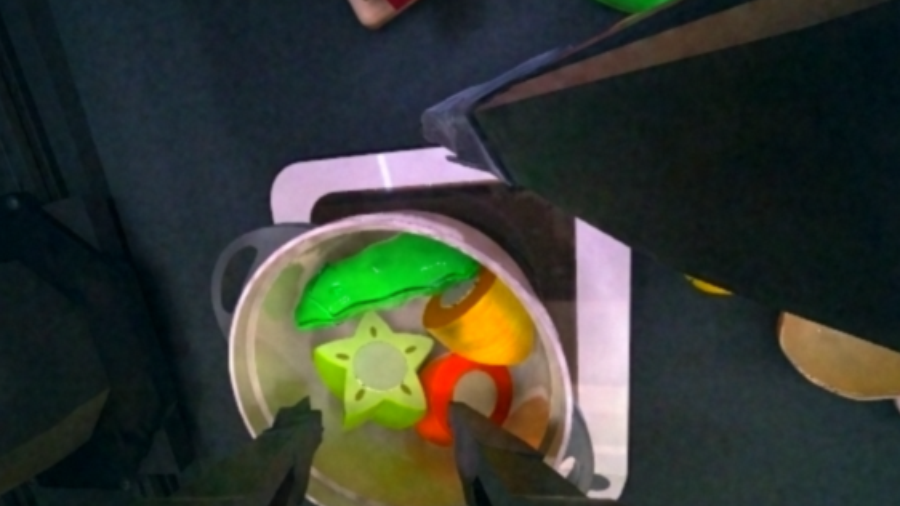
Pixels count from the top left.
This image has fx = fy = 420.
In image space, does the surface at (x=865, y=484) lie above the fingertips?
No
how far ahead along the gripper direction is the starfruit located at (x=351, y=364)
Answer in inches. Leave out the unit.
0.7
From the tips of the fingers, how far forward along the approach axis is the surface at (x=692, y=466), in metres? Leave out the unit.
0.049
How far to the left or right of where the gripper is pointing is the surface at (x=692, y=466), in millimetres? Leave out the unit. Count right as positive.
+151
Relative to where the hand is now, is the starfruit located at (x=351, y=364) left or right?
left
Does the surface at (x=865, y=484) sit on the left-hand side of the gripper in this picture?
No
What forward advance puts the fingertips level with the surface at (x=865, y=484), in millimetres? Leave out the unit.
31
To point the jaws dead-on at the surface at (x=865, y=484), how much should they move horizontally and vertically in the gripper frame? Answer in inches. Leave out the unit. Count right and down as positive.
[+8.5, +2.1]
